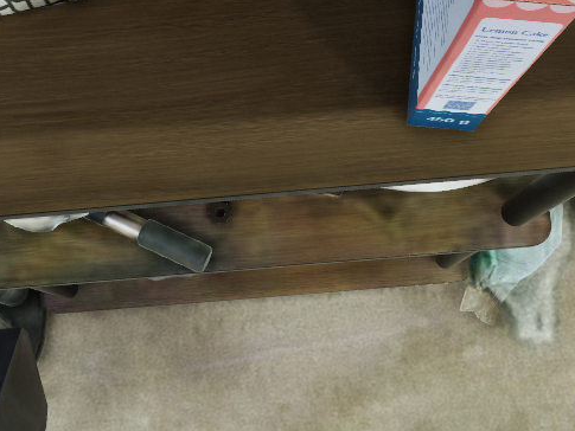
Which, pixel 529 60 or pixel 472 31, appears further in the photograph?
pixel 529 60

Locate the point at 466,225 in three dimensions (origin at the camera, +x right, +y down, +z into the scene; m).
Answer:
(0.175, 0.010, 0.806)

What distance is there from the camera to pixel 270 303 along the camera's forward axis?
1164mm

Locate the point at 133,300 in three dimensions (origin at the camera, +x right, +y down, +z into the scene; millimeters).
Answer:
(-216, 119, 1140)

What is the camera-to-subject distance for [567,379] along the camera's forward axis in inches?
45.20

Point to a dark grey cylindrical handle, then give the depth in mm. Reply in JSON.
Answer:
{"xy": [174, 243], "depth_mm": 773}

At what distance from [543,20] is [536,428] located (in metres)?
0.933

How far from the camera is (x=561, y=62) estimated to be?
0.469 meters

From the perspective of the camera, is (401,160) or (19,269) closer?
(401,160)

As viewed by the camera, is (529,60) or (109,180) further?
(109,180)

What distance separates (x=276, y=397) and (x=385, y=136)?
0.741 metres

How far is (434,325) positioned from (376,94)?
749mm

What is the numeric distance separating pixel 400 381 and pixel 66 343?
47.3cm

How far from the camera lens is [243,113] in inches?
18.21

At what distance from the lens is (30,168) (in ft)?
1.496

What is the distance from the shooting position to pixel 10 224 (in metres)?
0.805

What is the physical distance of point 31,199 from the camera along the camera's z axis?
0.453 m

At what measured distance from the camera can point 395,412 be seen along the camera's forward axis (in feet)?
3.719
